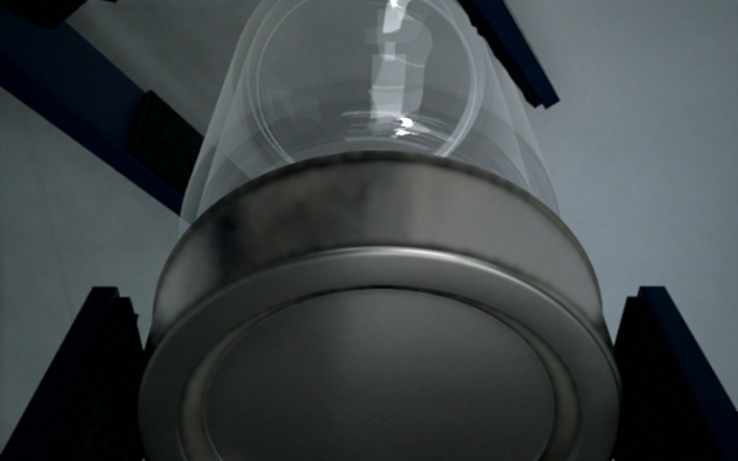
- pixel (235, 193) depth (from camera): 105 millimetres.
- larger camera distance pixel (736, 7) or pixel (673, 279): Pixel (673, 279).
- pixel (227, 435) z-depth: 112 millimetres.
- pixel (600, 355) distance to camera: 97 millimetres.
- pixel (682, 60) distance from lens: 207 millimetres.
